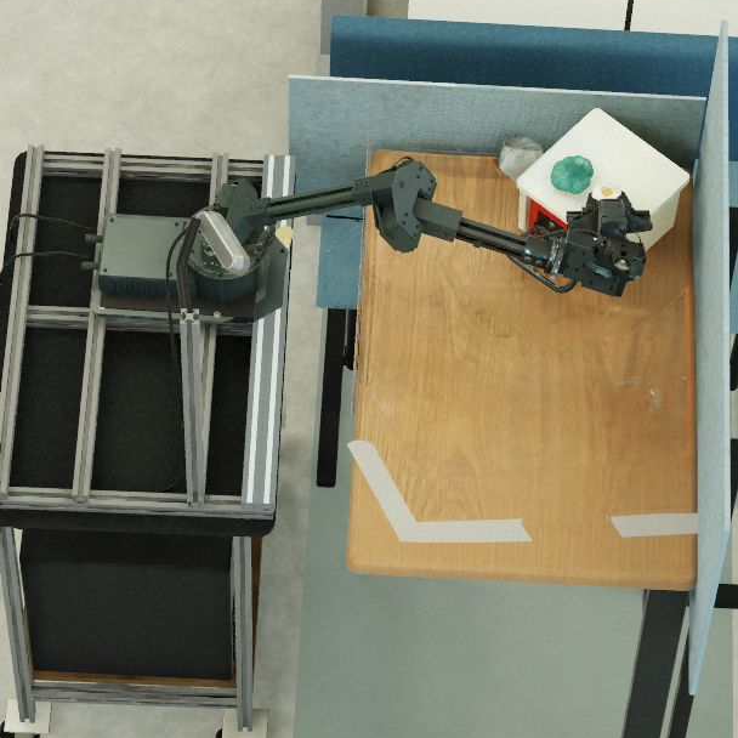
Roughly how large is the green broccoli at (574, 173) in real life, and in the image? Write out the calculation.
Physical size ≈ 4.8 cm
Endpoints: (552, 168), (590, 178)
Size in the image = √((590 − 552)² + (178 − 168)²) = 39 px
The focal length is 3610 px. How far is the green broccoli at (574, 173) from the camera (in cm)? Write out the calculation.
Distance from the camera = focal length × physical size / size in the image = 3610 × 4.8 / 39 = 444.3 cm
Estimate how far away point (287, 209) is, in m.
4.249
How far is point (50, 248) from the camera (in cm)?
449.1
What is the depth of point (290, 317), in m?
5.213
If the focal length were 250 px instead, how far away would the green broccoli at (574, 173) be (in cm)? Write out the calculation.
Distance from the camera = focal length × physical size / size in the image = 250 × 4.8 / 39 = 30.8 cm
